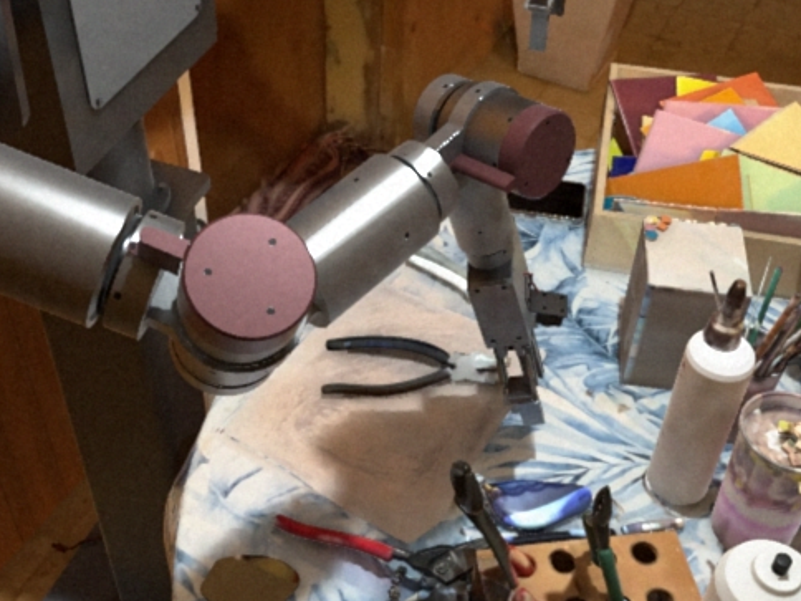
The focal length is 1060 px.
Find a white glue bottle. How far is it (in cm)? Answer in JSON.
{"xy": [689, 474], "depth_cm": 98.2}
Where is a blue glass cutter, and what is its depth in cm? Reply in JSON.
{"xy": [576, 499], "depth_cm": 100.4}
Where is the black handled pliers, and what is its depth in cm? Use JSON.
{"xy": [485, 361], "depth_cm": 112.6}
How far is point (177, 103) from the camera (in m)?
1.83
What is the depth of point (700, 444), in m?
0.95
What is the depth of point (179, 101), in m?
1.83
